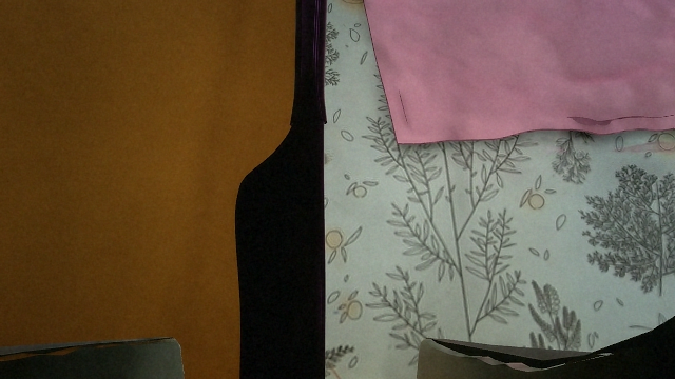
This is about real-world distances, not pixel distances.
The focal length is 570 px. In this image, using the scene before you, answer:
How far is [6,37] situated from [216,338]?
0.202 metres

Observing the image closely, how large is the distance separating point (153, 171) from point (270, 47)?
8.8cm

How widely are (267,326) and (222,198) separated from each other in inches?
6.63

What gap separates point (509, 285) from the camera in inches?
9.95

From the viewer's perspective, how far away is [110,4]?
31.0 centimetres

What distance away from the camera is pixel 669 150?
27.3cm

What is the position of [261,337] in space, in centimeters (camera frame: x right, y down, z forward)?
(-1.4, 2.8, 10.6)

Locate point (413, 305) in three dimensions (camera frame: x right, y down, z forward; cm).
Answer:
(3.4, 5.2, 25.1)

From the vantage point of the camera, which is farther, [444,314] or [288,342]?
[444,314]

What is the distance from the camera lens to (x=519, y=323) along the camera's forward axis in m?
0.247

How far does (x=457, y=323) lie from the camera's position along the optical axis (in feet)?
0.812

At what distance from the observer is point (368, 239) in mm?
262

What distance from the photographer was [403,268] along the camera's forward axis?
0.257 m

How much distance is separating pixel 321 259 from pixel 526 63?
224mm

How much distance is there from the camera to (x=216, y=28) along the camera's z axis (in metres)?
0.302

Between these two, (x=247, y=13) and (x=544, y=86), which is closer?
(x=544, y=86)

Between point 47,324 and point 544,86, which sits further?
point 544,86
